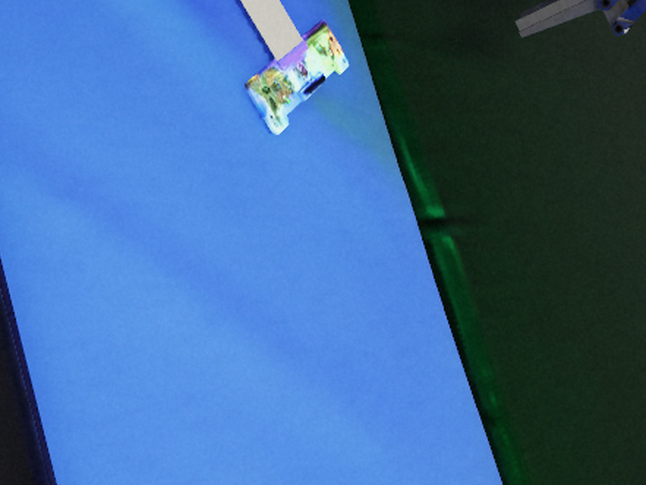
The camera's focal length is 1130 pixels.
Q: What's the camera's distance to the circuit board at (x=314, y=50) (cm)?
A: ~67.8 centimetres.
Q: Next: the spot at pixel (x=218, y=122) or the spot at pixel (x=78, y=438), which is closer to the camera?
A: The spot at pixel (x=78, y=438).
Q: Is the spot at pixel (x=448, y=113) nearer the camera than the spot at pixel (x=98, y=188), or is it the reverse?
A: The spot at pixel (x=98, y=188).
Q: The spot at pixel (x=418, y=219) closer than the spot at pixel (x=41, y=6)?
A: No.
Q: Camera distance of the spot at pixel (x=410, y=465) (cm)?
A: ~62.1 centimetres.
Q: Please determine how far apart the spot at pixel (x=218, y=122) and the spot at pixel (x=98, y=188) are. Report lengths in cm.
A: ~10.7 centimetres.
